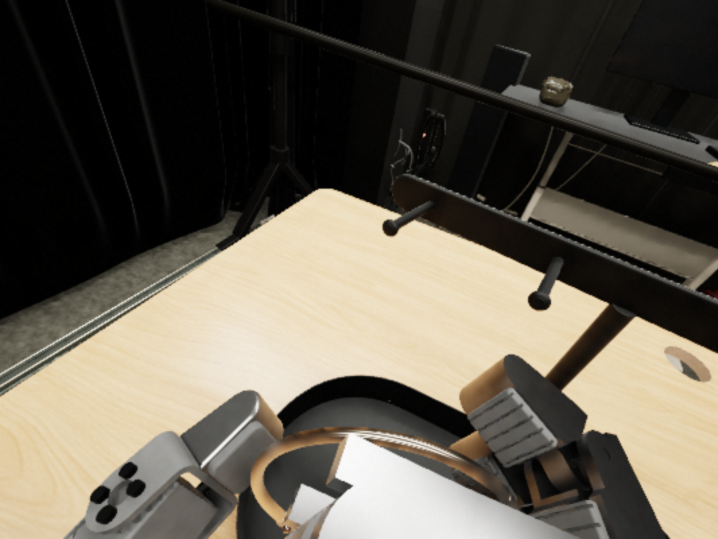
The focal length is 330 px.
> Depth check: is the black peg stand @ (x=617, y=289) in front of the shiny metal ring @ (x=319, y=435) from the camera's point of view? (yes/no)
no
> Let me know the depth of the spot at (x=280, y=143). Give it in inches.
The spot at (x=280, y=143) sits about 52.2 inches away.
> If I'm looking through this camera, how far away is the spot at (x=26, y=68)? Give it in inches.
About 30.7 inches from the camera.
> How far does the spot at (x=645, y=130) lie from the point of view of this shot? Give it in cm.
The depth is 115.1 centimetres.
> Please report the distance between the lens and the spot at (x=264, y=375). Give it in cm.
Around 28.8 centimetres.
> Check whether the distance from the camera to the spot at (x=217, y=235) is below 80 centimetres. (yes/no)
no
